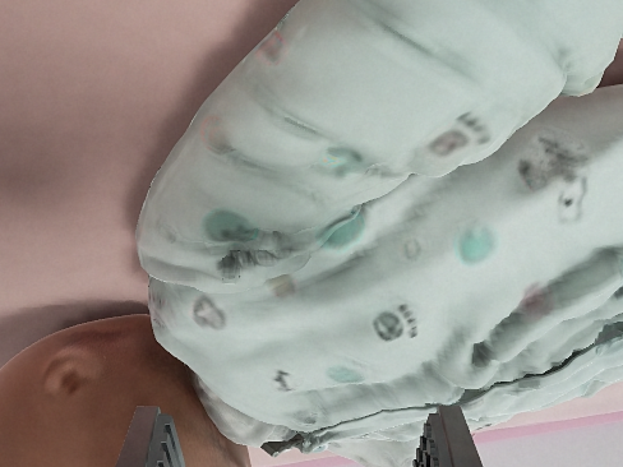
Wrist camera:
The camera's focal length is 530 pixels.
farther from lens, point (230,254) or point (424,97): point (230,254)
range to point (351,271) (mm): 162
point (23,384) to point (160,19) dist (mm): 164
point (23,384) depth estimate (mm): 214
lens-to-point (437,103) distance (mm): 106
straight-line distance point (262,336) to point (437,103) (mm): 102
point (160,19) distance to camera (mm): 132
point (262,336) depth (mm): 177
